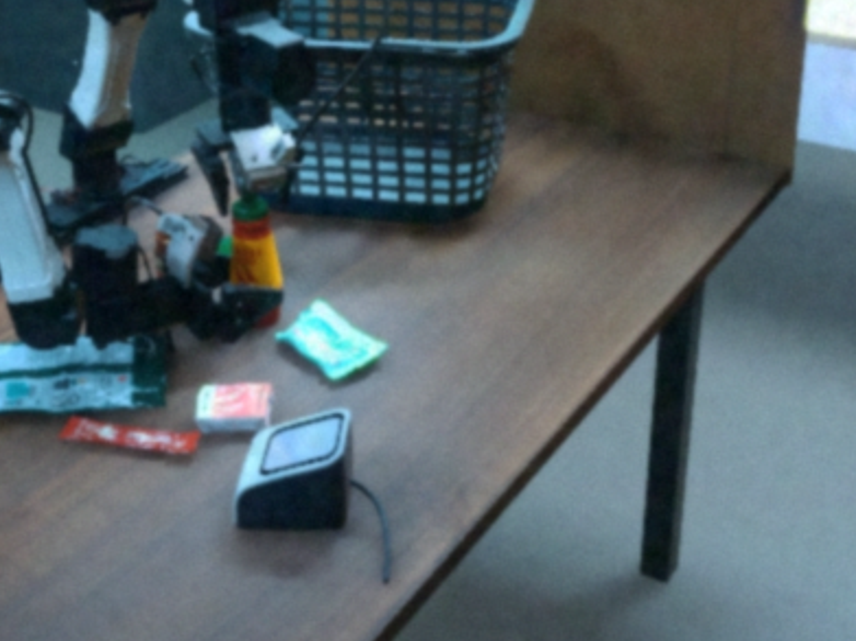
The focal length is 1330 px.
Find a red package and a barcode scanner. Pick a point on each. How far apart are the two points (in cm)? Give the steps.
Red package: pixel (154, 440), depth: about 136.1 cm
Barcode scanner: pixel (311, 478), depth: about 120.5 cm
Offset in the image plane: about 16.9 cm
Depth offset = 136.1 - 120.5 = 15.6 cm
Total distance = sqrt(offset in the image plane^2 + depth offset^2) = sqrt(16.9^2 + 15.6^2) = 23.0 cm
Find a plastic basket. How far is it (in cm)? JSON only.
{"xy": [443, 176], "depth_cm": 172.2}
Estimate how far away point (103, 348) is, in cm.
146.0
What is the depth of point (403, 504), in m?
1.279
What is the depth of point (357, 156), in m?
1.732
